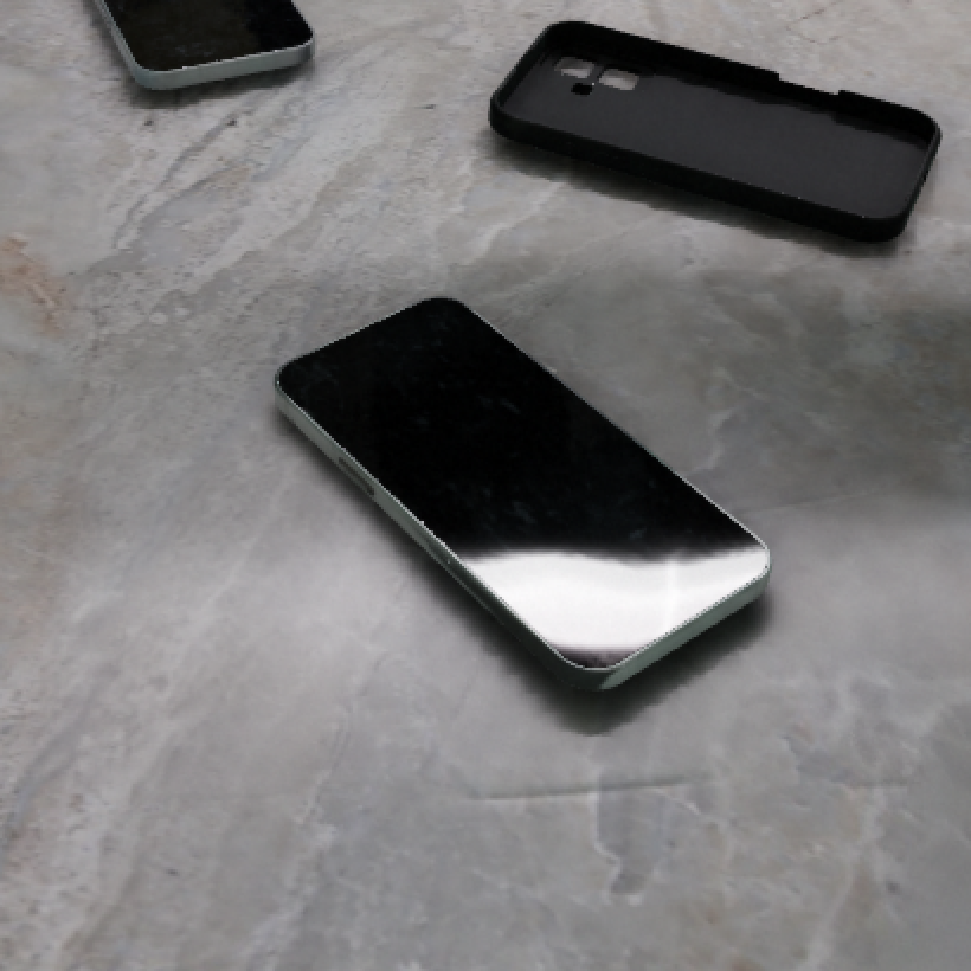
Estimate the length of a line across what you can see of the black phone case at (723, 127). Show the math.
Real span: about 15.2 cm
Edge pixels: (514, 68), (923, 185)
Apparent span = sqrt((923 - 514)^2 + (185 - 68)^2) = 425 px
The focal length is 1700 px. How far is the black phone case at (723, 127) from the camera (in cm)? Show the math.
Distance from the camera = focal length * real span / apparent span = 1700 * 15.2 / 425 = 60.8 cm
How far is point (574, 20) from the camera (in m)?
0.670
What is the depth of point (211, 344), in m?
0.529
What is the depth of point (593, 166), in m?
0.597
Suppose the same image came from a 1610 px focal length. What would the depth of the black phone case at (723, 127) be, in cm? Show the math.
Distance from the camera = focal length * real span / apparent span = 1610 * 15.2 / 425 = 57.6 cm
